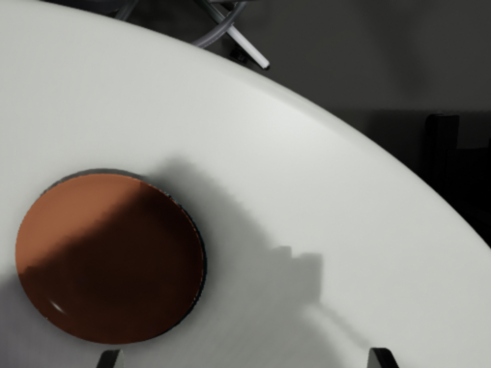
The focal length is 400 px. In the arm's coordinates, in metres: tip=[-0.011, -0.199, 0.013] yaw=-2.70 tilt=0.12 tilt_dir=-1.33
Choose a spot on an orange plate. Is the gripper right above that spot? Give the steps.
Orange plate: pixel (141, 252)
Going straight down, the gripper lands at: (237, 258)
Error right in the picture: about -0.052 m
Error up in the picture: about 0.007 m
Picture right, in the arm's axes = (cos(yaw), sin(yaw)) = (cos(-2.70), sin(-2.70)) = (-0.904, -0.427)
Picture up, in the arm's axes = (-sin(yaw), cos(yaw)) = (0.427, -0.904)
Move = error right * picture right + error up * picture up = -0.052 * (-0.904, -0.427) + 0.007 * (0.427, -0.904) = (0.050, 0.016) m
Goal = tip + move = (-0.011, -0.199) + (0.050, 0.016) = (0.039, -0.183) m
Distance to move = sqrt(0.050^2 + 0.016^2) = 0.052 m
Lined up (within 0.02 m)? 0.052 >= 0.02, so no
